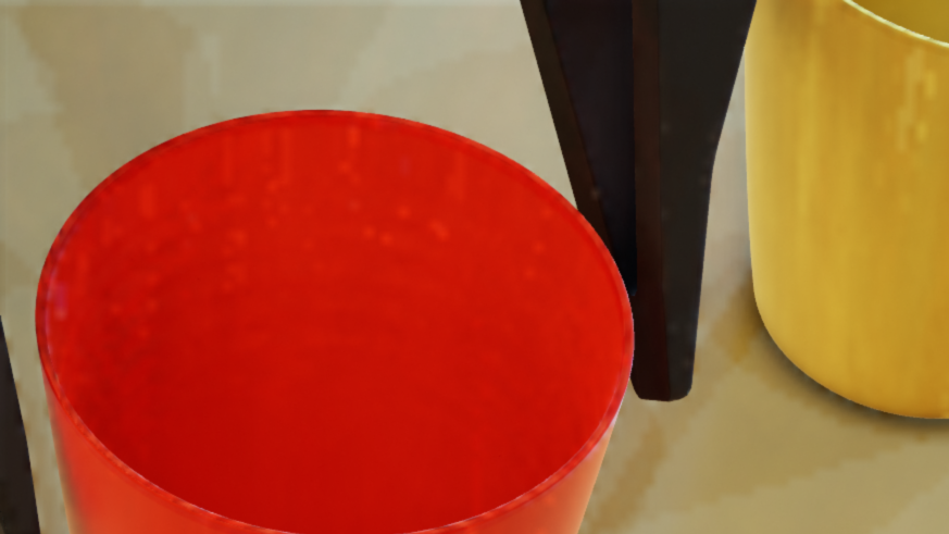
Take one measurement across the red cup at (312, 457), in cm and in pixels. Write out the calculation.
Real span ~ 6.9 cm
Edges: (47, 409), (586, 507)
Apparent span = sqrt((586 - 47)**2 + (507 - 409)**2) = 548 px
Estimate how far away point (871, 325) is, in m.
0.643
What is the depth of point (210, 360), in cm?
59.0
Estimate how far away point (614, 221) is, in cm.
58.4
